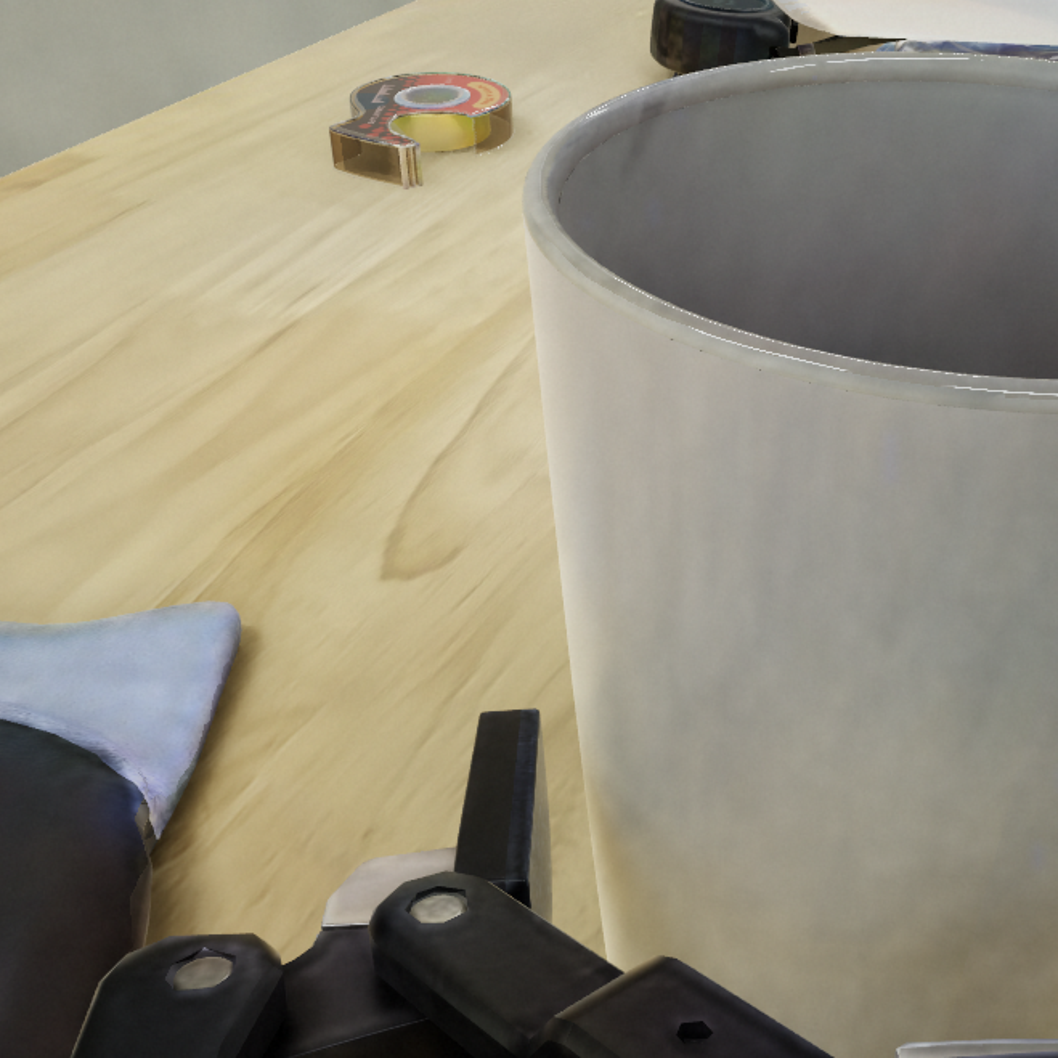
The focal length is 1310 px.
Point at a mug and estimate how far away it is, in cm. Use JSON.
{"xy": [1029, 516], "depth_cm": 9.5}
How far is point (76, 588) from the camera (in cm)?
27.8
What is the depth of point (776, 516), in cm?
10.2
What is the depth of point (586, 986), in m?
0.10
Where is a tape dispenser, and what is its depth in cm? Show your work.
Location: (379, 121)
Edge pixels: (330, 138), (511, 121)
Apparent span = sqrt((511 - 330)^2 + (138 - 121)^2) = 182 px
Physical span: about 7.1 cm
Depth = focal length * physical span / apparent span = 1310 * 7.1 / 182 = 51.1 cm
